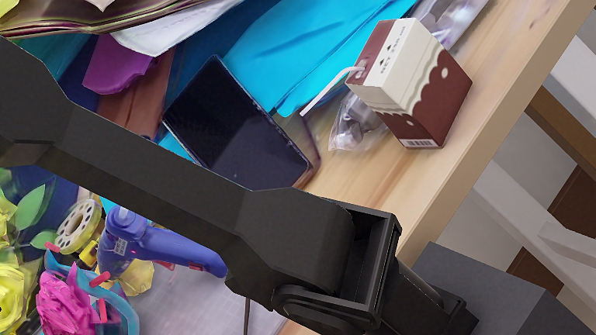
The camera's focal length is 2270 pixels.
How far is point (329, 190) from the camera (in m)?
1.836
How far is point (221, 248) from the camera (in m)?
1.574
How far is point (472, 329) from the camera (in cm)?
163.3
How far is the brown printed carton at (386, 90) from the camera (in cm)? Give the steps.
Real span ≈ 9.3 cm
Edge pixels: (354, 63), (444, 140)
Apparent span = √((444 − 354)² + (140 − 63)²) = 118 px
Depth = focal length × real span / apparent span = 2270 × 9.3 / 118 = 178.9 cm
